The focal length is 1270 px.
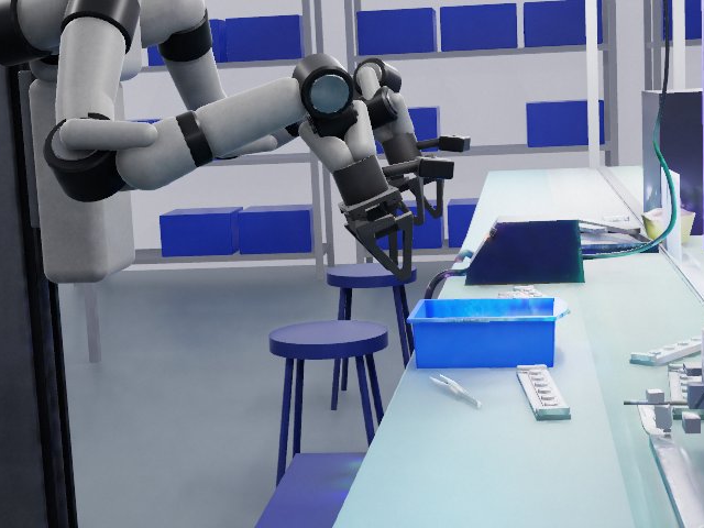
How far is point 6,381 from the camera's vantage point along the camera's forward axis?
184.6 cm

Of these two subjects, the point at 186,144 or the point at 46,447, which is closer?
the point at 186,144

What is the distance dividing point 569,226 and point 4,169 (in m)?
1.042

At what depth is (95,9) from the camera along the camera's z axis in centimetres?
154.8

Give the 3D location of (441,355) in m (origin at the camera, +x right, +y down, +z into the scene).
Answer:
(0.121, 0.124, 1.710)

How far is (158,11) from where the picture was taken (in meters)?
1.923

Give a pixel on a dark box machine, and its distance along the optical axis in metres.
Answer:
[521, 238], 2.350 metres

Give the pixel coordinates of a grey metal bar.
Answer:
(645, 360)

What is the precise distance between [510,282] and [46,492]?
943 mm

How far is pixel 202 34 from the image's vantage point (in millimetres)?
1970

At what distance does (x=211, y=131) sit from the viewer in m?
1.433

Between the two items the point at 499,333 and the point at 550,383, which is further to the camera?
the point at 499,333

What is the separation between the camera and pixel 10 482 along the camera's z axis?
73.58 inches

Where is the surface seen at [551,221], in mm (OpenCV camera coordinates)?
(369, -78, 2338)

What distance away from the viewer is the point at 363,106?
1.516m

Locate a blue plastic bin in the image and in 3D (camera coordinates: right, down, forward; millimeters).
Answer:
(476, 323), at (167, 80, 1693)

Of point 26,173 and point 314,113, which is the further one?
point 26,173

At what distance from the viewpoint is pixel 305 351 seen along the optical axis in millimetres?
3252

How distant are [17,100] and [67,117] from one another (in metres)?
0.358

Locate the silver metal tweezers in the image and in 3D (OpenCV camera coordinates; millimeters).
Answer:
[455, 388], at (128, 153, 1556)

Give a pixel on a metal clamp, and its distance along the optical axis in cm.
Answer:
[663,425], 130.1 cm

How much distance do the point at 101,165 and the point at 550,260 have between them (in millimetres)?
1130
